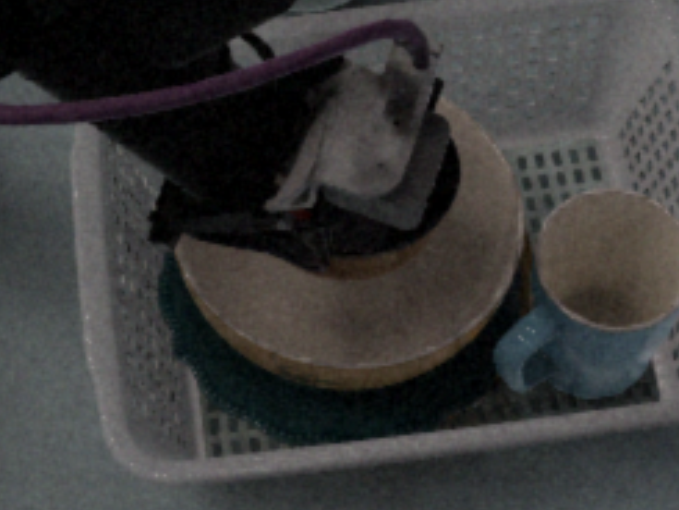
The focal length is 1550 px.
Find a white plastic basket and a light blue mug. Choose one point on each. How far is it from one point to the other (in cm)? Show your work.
White plastic basket: pixel (669, 31), depth ≈ 87.3 cm
Light blue mug: pixel (605, 342), depth ≈ 79.8 cm
Gap in the image plane ≈ 18.3 cm
Depth gap = 87.3 - 79.8 = 7.5 cm
Distance = sqrt(gap in the image plane^2 + depth gap^2) = sqrt(18.3^2 + 7.5^2) = 19.8 cm
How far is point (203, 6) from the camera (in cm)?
55.5
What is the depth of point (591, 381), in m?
0.859
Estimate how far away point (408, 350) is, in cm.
85.5
